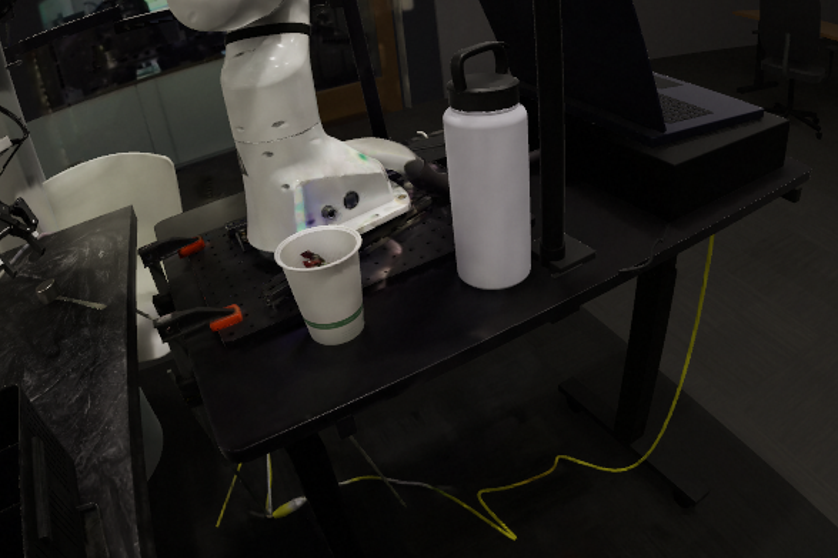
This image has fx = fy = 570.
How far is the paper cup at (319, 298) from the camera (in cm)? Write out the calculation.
Real span ≈ 12.8 cm
Opposite edges: (316, 227), (321, 343)
Span in the image = √((321 − 316)² + (343 − 227)²) = 116 px
Depth = focal length × real span ÷ span in the image = 570 × 12.8 ÷ 116 = 62.9 cm
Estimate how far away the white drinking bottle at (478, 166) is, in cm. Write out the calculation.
Real span ≈ 8.8 cm
Opposite edges: (448, 170), (529, 162)
Span in the image = √((529 − 448)² + (170 − 162)²) = 81 px
Depth = focal length × real span ÷ span in the image = 570 × 8.8 ÷ 81 = 61.9 cm
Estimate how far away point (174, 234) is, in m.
0.908
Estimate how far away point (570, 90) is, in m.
0.898
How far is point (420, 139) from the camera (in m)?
1.137
